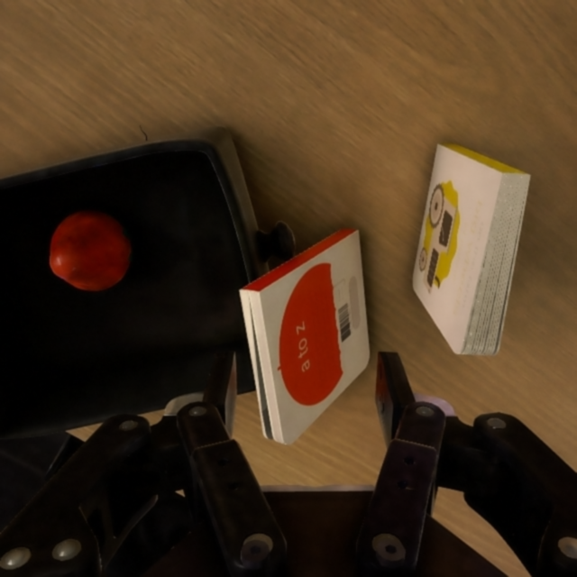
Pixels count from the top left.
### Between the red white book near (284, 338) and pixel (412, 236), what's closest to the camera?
The red white book near (284, 338)

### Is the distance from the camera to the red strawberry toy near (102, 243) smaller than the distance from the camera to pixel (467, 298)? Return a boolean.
False

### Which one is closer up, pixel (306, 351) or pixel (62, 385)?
Pixel (306, 351)

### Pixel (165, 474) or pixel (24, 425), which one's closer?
Pixel (165, 474)

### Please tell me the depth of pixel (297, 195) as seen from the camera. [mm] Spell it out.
Three hundred forty-two millimetres

